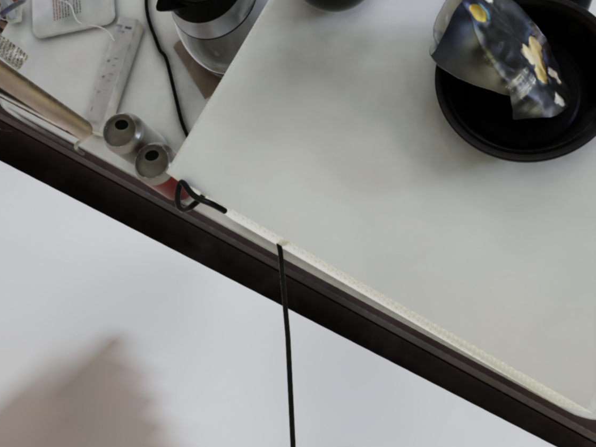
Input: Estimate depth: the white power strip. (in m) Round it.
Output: 1.29 meters
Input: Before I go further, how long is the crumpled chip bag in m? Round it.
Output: 0.16 meters
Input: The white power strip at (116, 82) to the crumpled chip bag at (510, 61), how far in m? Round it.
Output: 0.72 meters
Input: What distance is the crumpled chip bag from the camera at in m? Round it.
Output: 0.76 meters
